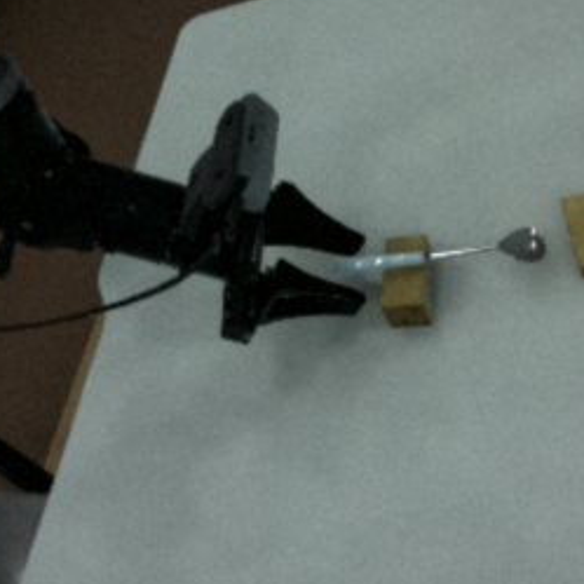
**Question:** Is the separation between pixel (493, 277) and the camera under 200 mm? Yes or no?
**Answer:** no

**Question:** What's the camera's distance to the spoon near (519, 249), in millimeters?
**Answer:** 512 mm

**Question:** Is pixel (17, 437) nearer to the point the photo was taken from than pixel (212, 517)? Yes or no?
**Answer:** no

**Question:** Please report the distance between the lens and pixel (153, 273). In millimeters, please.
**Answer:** 662 mm

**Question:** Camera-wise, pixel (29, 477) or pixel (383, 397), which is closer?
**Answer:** pixel (383, 397)

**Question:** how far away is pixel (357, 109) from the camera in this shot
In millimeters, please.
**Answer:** 690 mm

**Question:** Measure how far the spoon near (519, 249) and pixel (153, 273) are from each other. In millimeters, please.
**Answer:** 311 mm

